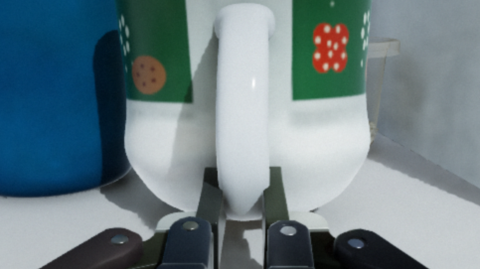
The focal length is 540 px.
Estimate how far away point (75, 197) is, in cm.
27.9
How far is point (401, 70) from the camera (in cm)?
38.6
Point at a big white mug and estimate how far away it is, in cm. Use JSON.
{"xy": [227, 104], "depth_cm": 16.6}
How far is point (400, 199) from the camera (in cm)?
27.9
